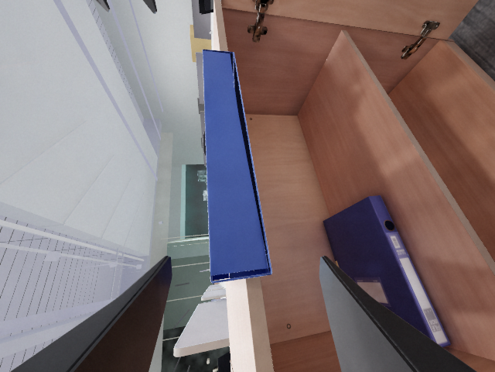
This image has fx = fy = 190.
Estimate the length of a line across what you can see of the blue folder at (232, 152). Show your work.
Actual span: about 27.0 cm
Opposite edges: (225, 51), (241, 278)
Span in the image = sqrt((241 - 225)^2 + (278 - 51)^2) = 228 px
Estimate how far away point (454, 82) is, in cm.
64.7
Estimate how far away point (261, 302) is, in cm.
20.6
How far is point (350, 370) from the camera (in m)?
0.067
